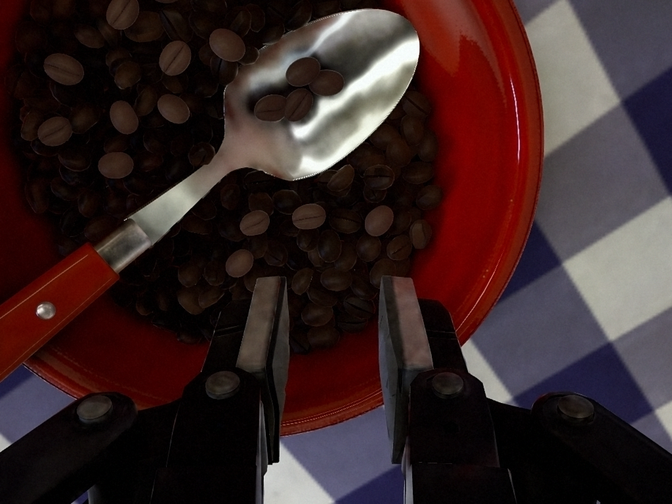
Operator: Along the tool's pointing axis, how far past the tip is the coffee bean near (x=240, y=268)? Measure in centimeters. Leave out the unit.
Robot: 4
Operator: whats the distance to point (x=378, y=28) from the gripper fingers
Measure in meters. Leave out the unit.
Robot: 0.09
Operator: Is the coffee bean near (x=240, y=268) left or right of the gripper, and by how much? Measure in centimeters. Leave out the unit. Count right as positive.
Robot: -3
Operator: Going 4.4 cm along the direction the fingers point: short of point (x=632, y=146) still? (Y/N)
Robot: Y.
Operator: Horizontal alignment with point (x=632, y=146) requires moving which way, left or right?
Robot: right
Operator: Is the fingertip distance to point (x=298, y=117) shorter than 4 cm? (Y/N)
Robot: N.
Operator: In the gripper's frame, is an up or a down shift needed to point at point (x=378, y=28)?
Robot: up
